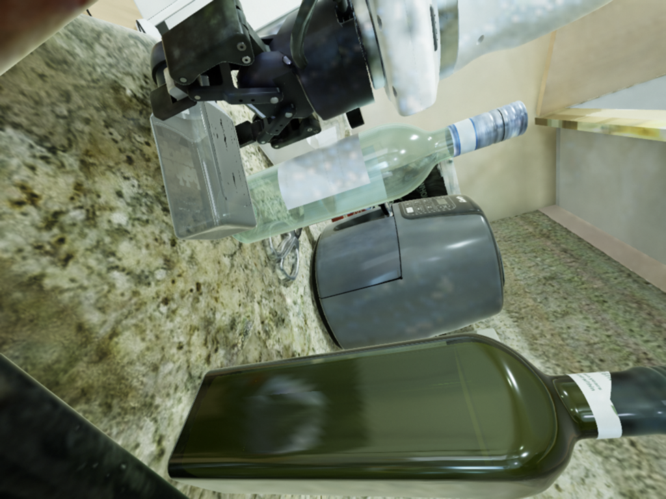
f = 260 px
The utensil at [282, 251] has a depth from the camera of 37.8 cm.
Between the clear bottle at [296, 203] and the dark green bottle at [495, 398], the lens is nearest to the dark green bottle.
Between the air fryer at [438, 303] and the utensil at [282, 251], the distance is 26.8 cm.
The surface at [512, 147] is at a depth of 75.1 cm.
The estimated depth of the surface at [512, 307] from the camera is 54.9 cm.
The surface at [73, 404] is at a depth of 13.9 cm.
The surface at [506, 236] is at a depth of 76.2 cm.
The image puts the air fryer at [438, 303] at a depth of 43.3 cm.
